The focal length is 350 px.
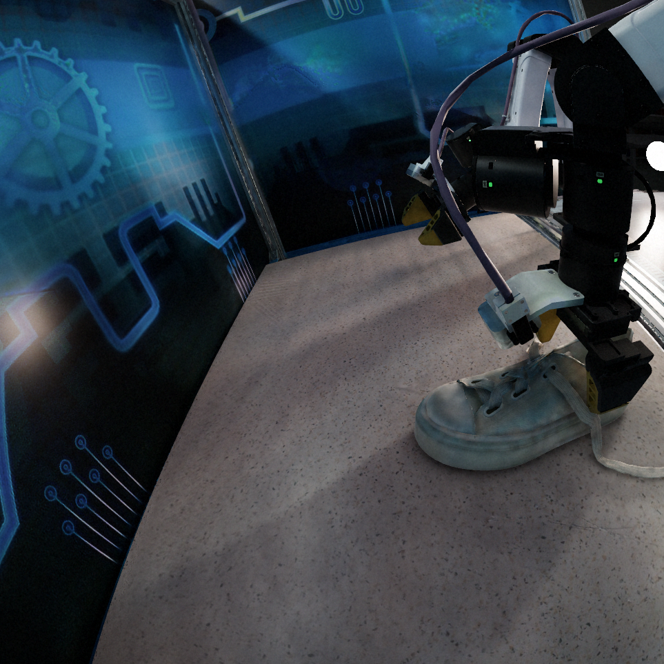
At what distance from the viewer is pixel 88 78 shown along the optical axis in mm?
345

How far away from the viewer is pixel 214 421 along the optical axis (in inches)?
18.54

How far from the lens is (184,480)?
1.276 ft

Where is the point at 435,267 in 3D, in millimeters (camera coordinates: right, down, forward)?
(205, -128, 661)

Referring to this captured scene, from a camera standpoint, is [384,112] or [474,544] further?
[384,112]

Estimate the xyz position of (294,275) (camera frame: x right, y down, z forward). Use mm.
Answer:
(-90, -138, 832)

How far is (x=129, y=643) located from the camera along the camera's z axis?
20.6 cm

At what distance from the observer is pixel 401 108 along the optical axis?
77.1 cm

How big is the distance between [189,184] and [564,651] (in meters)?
0.87

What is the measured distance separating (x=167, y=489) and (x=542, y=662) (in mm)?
445

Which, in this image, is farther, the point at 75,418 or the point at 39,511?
the point at 75,418

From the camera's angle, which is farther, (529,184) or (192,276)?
(192,276)

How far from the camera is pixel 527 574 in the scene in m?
0.20

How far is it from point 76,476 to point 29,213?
305 mm

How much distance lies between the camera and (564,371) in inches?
10.46

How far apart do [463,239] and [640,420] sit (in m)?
0.57

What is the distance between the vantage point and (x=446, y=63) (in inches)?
26.89
